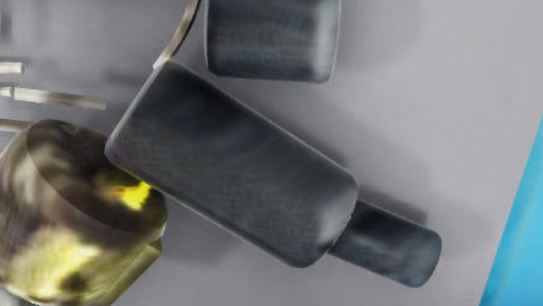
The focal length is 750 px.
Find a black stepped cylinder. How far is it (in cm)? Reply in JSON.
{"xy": [197, 127], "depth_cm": 7.2}
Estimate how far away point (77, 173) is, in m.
0.07
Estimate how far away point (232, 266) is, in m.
0.09
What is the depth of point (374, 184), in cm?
8.9
